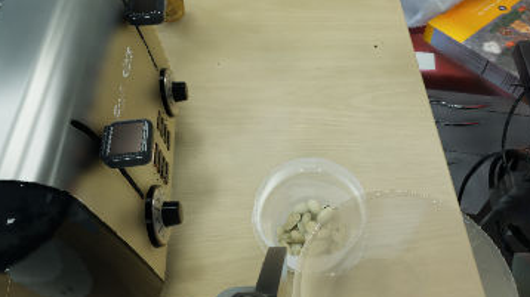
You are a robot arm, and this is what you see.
From the hand camera's perspective, pixel (6,107) is offset from the gripper centerline by 2.3 inches up.
For alignment with the clear plastic bowl at (310,176), the direction of travel is left.
The vertical component of pixel (15,164)'s offset from the gripper axis, in the wrist image, is 1.3 inches up.
Counting only the direction the gripper points, the clear plastic bowl at (310,176) is ahead of the jaw tips by 7.0 inches.
Looking through the camera, pixel (15,164) is about 7.7 inches away.
The horizontal offset in the image from the tool tip to pixel (6,107) is 7.9 inches left.
In this image, pixel (15,164) sits on the gripper's left.
